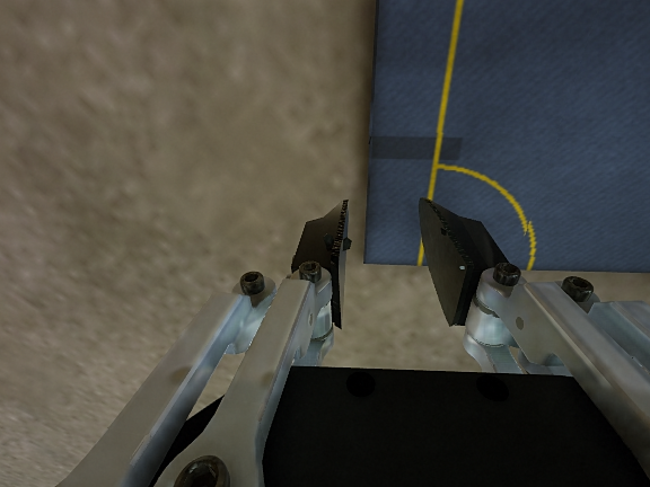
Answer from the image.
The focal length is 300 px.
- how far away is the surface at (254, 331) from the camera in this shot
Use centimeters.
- 6 cm.
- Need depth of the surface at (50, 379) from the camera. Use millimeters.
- 258 mm.
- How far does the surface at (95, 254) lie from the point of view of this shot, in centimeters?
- 19 cm.
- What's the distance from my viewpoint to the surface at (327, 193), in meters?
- 0.16 m.
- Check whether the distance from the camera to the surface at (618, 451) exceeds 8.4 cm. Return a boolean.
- False
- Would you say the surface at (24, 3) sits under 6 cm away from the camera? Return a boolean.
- False
